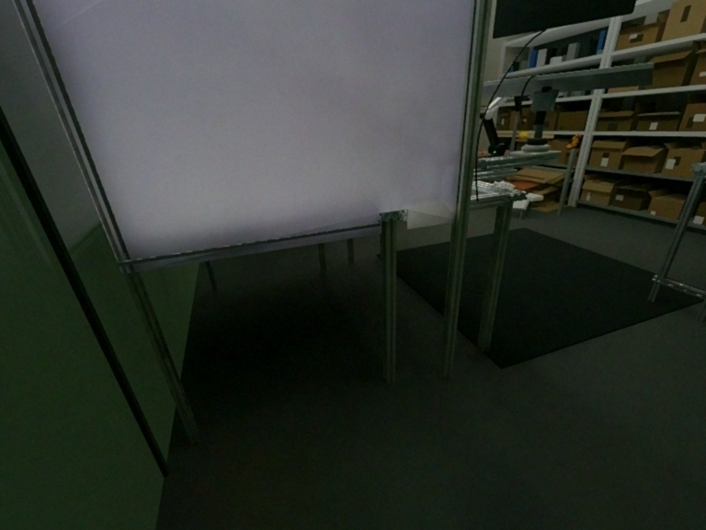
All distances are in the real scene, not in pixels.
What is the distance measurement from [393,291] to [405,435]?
1.704 ft

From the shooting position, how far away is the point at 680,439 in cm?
105.9

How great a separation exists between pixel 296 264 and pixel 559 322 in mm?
1828

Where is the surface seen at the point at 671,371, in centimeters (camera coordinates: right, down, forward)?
(135.7, 45.2, 133.1)

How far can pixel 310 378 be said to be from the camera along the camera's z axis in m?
1.403

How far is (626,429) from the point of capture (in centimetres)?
110.3

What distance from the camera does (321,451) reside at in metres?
1.088

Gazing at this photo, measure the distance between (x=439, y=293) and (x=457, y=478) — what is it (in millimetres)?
1145

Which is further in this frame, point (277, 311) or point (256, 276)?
point (256, 276)

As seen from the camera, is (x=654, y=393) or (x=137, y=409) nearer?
(x=137, y=409)

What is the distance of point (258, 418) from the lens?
4.022 feet

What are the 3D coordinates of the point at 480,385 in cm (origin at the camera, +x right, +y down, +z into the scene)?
(53.7, 50.6, 131.8)

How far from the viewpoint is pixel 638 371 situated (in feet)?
4.398

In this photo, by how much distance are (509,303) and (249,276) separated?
1815 millimetres

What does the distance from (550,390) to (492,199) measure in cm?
81.6

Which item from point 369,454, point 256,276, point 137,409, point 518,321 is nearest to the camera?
point 137,409

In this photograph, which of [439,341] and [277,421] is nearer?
[277,421]

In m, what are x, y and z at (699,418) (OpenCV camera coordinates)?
(1.248, 0.552, 1.127)

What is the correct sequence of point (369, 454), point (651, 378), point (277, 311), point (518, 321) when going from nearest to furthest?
point (369, 454), point (651, 378), point (518, 321), point (277, 311)

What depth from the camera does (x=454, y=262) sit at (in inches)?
44.57

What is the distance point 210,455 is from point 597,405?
144.6 cm

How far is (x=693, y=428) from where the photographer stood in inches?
43.02

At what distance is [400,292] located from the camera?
206.3 centimetres
